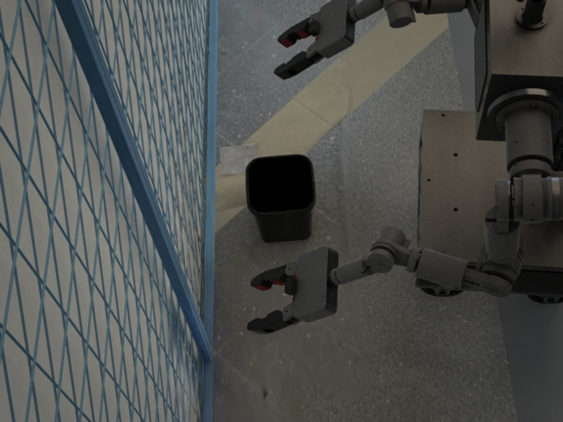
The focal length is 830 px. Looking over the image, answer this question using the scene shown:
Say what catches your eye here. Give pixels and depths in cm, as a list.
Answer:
- black bin (288, 215): 258.7 cm
- grey cloth (228, 155): 298.4 cm

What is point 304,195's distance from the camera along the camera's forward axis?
2858mm

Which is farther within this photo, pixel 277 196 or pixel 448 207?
pixel 277 196

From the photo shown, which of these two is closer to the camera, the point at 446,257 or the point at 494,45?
the point at 494,45

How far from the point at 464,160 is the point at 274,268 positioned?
65.7 cm

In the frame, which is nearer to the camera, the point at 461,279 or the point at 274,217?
the point at 461,279

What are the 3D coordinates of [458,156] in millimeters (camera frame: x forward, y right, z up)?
(2429, 520, 161)

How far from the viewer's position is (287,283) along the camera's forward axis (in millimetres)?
2138

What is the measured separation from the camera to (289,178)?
9.124 feet

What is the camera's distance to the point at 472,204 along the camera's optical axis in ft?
7.689

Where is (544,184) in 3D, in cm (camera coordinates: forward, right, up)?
(164.3, 52.3, 5.2)

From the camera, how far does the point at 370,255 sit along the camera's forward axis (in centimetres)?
197.2

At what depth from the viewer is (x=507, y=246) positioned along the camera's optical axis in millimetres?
1796

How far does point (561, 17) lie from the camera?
5.885ft

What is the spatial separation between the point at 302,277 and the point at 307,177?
0.672 metres

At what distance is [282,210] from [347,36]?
0.708 metres

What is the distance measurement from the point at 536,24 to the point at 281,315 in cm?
94.7

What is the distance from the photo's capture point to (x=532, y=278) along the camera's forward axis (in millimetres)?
2297
